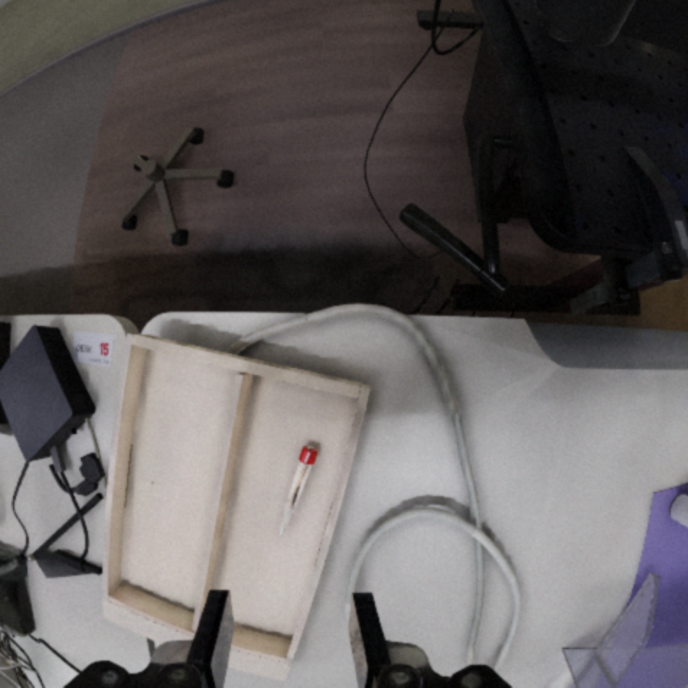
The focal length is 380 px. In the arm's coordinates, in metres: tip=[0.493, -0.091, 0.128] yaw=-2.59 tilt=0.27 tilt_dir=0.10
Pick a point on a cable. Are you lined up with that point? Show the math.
Cable: at (414, 333)
Spot straight below the gripper: (339, 493)
Gap right in the image ≈ 0.051 m
Gap up in the image ≈ 0.110 m
Image right, in the arm's axes = (cos(yaw), sin(yaw)) = (cos(-2.59), sin(-2.59)) = (-0.852, -0.524)
Image up, in the arm's axes = (-sin(yaw), cos(yaw)) = (0.524, -0.852)
Move = gap right × image right + gap up × image up = 0.051 × (-0.852, -0.524) + 0.110 × (0.524, -0.852) = (0.014, -0.120) m
New position = tip + move = (0.493, -0.091) + (0.014, -0.120) = (0.507, -0.211) m
Distance to move = √(0.014² + (-0.120)²) = 0.121 m
Lined up (within 0.02 m)? 0.121 ≥ 0.02, so no
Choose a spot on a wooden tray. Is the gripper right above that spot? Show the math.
Wooden tray: at (241, 446)
Spot straight below the gripper: (339, 493)
Gap right in the image ≈ -0.077 m
Gap up in the image ≈ 0.025 m
Image right, in the arm's axes = (cos(yaw), sin(yaw)) = (cos(-2.59), sin(-2.59)) = (-0.852, -0.524)
Image up, in the arm's axes = (-sin(yaw), cos(yaw)) = (0.524, -0.852)
Move = gap right × image right + gap up × image up = -0.077 × (-0.852, -0.524) + 0.025 × (0.524, -0.852) = (0.079, 0.019) m
New position = tip + move = (0.493, -0.091) + (0.079, 0.019) = (0.572, -0.072) m
Distance to move = √(0.079² + 0.019²) = 0.081 m
Lined up (within 0.02 m)? 0.081 ≥ 0.02, so no
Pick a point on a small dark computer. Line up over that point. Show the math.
Small dark computer: at (42, 372)
Spot straight below the gripper: (339, 493)
Gap right in the image ≈ -0.280 m
Gap up in the image ≈ 0.078 m
Image right, in the arm's axes = (cos(yaw), sin(yaw)) = (cos(-2.59), sin(-2.59)) = (-0.852, -0.524)
Image up, in the arm's axes = (-sin(yaw), cos(yaw)) = (0.524, -0.852)
Move = gap right × image right + gap up × image up = -0.280 × (-0.852, -0.524) + 0.078 × (0.524, -0.852) = (0.279, 0.080) m
New position = tip + move = (0.493, -0.091) + (0.279, 0.080) = (0.772, -0.011) m
Distance to move = √(0.279² + 0.080²) = 0.290 m
Lined up before the move (within 0.02 m)? 0.290 ≥ 0.02, so no
